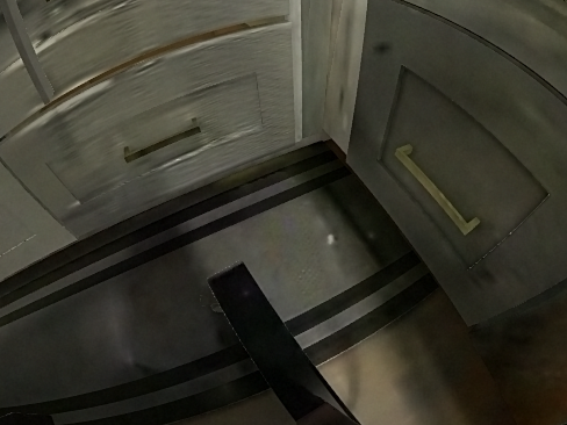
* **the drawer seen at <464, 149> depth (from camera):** 25.5 centimeters
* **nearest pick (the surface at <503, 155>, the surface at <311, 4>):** the surface at <503, 155>
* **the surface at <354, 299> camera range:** 49.3 centimeters
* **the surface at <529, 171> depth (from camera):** 18.2 centimeters
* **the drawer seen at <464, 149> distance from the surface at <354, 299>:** 34.4 centimeters
